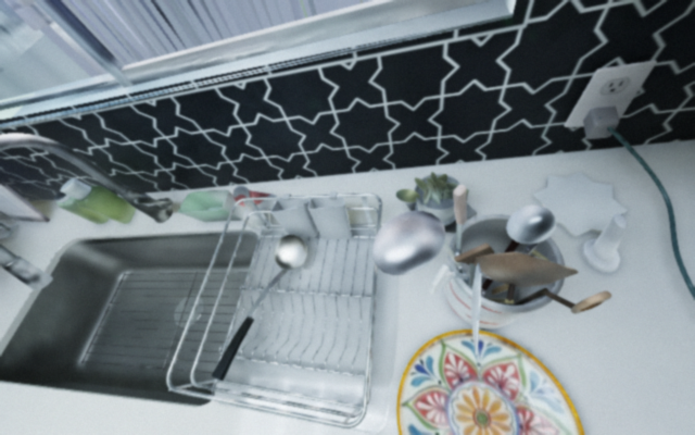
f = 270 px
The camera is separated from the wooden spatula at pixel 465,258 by 11.2 in.
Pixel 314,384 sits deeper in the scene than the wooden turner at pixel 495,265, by 8.1 in.
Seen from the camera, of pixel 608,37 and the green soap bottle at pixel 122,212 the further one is the green soap bottle at pixel 122,212.
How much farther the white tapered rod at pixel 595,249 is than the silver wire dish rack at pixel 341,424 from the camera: 4.7 in.
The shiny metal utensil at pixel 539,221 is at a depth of 11.1 in.
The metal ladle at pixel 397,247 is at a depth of 10.8 in.
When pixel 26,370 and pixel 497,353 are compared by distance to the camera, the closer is pixel 497,353.
